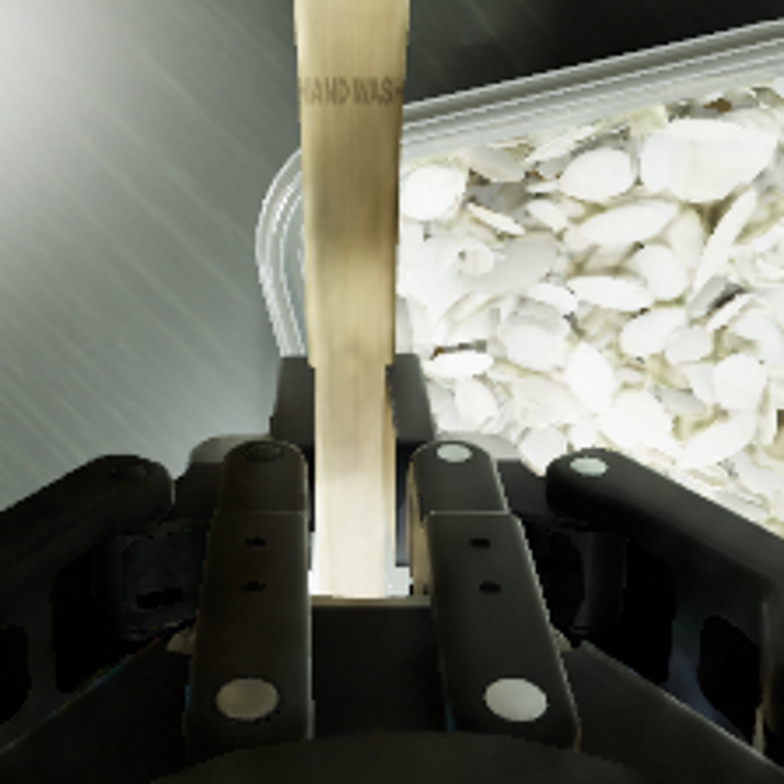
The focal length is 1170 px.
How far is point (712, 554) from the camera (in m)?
0.14
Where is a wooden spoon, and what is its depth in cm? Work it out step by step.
Position in the image: (358, 134)
Opposite edges: (297, 64), (406, 64)
Size in the image = 406 - 297 = 109 px
Actual size ≈ 1.7 cm
Distance from the camera = focal length * actual size / size in the image = 1170 * 1.7 / 109 = 18.2 cm
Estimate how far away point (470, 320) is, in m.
0.28
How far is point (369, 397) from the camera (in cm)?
20.3
